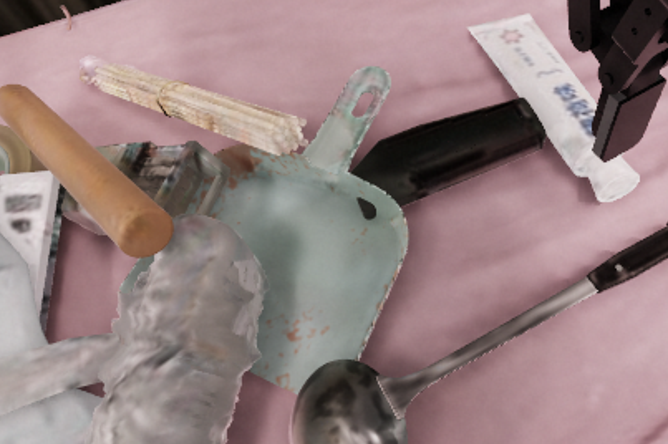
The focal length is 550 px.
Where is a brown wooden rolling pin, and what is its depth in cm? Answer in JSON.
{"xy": [19, 110], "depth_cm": 35.4}
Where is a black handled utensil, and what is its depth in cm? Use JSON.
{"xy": [325, 416], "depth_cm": 25.1}
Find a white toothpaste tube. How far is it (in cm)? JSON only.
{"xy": [534, 78], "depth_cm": 38.0}
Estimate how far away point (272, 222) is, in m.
0.36
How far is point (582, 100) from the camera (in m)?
0.36
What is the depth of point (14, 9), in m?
0.68
